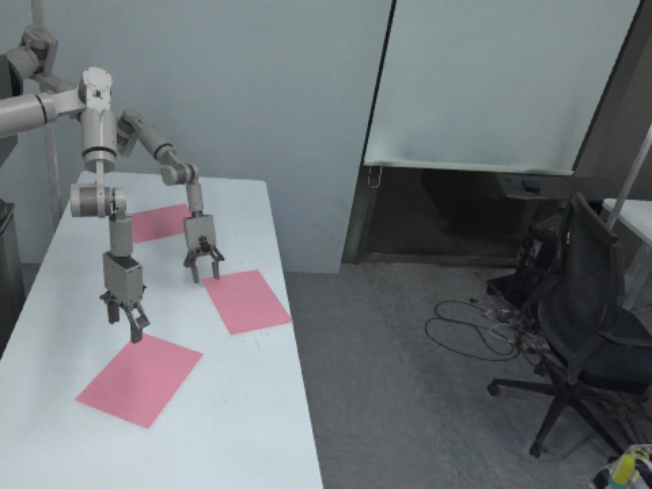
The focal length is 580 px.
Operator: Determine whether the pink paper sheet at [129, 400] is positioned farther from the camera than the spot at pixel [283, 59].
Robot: No.
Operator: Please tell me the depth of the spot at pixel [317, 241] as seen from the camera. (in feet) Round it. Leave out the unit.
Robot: 11
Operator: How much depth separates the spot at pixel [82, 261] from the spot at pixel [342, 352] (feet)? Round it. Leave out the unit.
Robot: 3
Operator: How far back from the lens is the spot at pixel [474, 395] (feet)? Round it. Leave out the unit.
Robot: 9
